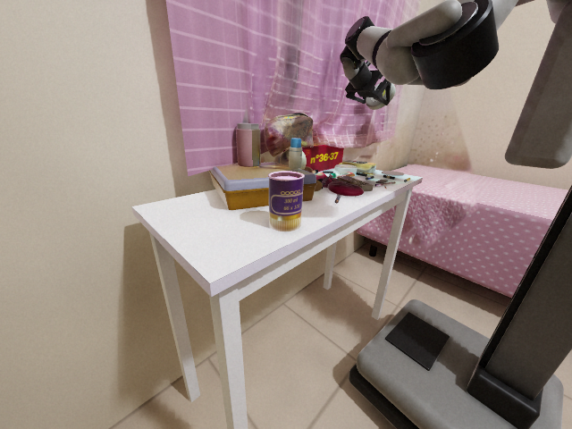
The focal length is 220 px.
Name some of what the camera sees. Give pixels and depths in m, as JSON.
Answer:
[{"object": "purple tin", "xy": [290, 203], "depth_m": 0.412}, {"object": "zip pouch", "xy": [282, 127], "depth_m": 0.744}, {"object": "shallow storage box", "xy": [231, 203], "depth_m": 0.514}]

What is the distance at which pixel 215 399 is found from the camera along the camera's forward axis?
809 millimetres

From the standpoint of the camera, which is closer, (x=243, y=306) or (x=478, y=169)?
(x=243, y=306)

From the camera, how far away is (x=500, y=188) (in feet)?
4.55

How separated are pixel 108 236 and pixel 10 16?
1.447 ft

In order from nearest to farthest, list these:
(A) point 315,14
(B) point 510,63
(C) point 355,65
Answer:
(C) point 355,65 → (A) point 315,14 → (B) point 510,63

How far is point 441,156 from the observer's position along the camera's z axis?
1.89 m

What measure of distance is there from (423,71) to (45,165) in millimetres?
715

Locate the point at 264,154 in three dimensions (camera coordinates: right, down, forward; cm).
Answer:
(-8.6, -23.1, 85.9)

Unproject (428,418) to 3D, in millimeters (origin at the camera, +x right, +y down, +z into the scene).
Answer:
(389, 563, 628)

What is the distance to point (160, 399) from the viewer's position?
801 mm

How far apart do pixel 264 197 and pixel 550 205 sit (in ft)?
4.74

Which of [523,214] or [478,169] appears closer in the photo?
[523,214]

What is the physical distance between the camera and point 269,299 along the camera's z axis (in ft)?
3.79

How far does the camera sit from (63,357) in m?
0.57

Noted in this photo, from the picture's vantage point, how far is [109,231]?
1.854 ft

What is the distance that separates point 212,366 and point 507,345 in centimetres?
97.8

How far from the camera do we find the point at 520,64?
147.7 cm
